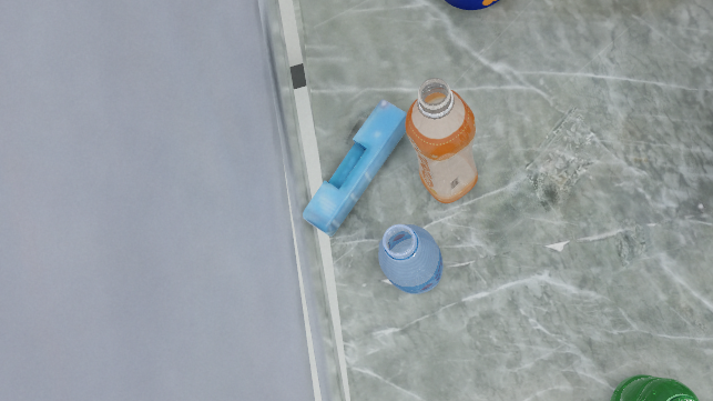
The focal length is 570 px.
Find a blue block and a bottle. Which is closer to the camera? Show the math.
Blue block: at (328, 197), depth ~ 66.5 cm
Bottle: at (442, 163), depth ~ 55.0 cm
Depths: 55.0 < 66.5
Answer: bottle
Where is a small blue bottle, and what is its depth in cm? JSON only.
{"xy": [407, 259], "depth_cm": 53.0}
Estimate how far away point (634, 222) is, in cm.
64.0
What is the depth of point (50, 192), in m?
0.32
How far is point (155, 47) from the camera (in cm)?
48.4
